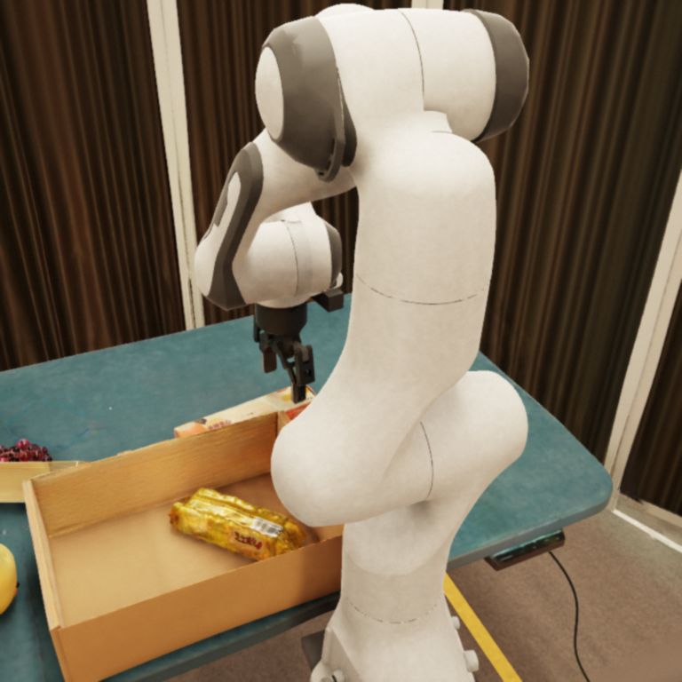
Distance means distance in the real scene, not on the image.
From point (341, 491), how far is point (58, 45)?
3.956ft

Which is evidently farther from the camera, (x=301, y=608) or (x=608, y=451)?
(x=608, y=451)

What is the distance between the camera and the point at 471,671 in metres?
0.864

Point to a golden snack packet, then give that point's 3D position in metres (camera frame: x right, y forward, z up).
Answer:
(265, 543), at (-0.100, 1.028, -0.266)

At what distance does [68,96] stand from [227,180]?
2.878 ft

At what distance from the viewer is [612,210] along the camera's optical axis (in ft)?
5.652

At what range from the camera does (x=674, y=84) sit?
1.560 meters

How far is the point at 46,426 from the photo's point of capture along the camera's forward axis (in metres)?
1.289

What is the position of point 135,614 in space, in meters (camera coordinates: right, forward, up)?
(-0.230, 0.874, -0.306)

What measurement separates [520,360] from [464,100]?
4.776 ft

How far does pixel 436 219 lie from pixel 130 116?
1.255 metres

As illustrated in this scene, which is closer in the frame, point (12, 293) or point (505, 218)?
point (12, 293)

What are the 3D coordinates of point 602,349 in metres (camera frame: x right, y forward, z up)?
(0.641, 1.914, -0.021)

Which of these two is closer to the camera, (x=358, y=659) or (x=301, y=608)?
(x=358, y=659)

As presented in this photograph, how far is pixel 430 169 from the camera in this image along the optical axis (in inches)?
21.45

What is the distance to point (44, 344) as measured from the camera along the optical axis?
1.772 m

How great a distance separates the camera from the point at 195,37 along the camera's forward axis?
5.236ft

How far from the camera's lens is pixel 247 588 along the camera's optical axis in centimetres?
93.6
